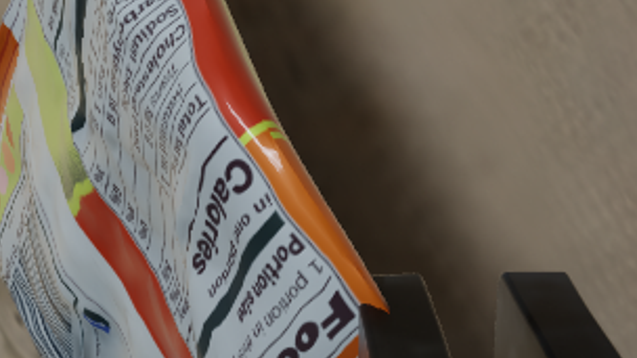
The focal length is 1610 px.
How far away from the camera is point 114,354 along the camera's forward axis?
242mm

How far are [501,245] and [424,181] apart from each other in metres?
0.015

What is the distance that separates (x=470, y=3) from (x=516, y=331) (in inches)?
2.97

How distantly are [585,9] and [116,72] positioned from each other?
0.211 ft

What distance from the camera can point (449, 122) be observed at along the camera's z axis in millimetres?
232

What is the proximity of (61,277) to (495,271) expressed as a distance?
2.51 inches

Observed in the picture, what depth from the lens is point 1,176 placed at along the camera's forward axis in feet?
0.903

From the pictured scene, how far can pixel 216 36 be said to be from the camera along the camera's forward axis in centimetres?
17.5

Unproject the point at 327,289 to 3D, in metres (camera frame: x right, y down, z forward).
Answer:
(0.001, 0.011, 0.162)

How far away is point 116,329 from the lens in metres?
0.235

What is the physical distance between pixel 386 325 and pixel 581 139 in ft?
0.240

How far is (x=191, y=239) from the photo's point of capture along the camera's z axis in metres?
0.181

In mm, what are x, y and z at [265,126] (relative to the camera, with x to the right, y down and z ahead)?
(-6, -5, 168)

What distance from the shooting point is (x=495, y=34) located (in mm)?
223

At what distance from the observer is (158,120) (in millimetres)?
180

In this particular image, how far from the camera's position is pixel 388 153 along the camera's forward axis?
24.0cm

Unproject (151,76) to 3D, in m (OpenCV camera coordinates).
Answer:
(-0.019, -0.012, 0.181)

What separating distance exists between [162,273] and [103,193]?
0.015 m
